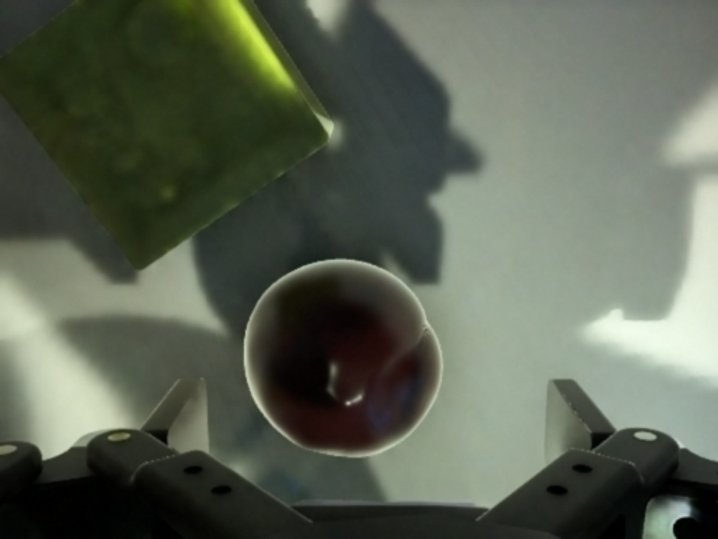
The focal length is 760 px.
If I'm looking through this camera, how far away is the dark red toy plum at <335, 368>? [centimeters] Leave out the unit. 18.0
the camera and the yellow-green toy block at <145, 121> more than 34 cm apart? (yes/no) no
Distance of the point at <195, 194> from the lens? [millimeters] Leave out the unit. 171
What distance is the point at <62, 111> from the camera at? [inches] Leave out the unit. 6.5
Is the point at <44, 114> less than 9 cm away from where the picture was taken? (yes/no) no
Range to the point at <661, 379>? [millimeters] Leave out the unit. 238
